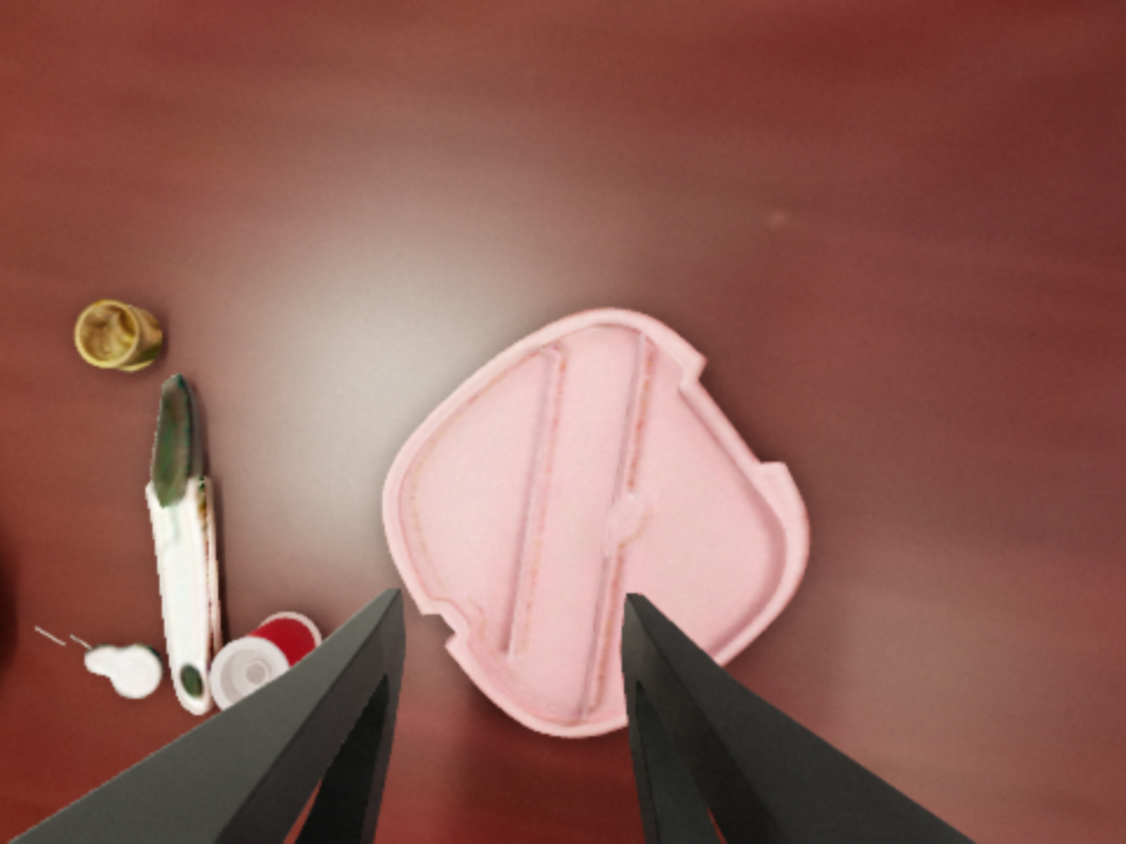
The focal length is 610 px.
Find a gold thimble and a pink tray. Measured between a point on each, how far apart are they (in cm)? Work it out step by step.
Gold thimble: pixel (116, 345), depth ~ 20.3 cm
Pink tray: pixel (510, 493), depth ~ 19.3 cm
Offset across the image ~ 13.9 cm
Depth offset = 20.3 - 19.3 = 1.0 cm
Total distance = sqrt(offset across the image**2 + depth offset**2) = sqrt(13.9**2 + 1.0**2) = 13.9 cm
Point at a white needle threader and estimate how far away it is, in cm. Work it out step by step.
Position in the image: (134, 662)
Opposite edges: (86, 665), (163, 674)
Apparent size = sqrt((163 - 86)**2 + (674 - 665)**2) = 78 px
Actual size ~ 2.6 cm
Distance from the camera = focal length * actual size / apparent size = 610 * 2.6 / 78 = 20.3 cm
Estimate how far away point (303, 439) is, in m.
0.200
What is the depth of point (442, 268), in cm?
20.0
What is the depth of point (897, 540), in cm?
18.9
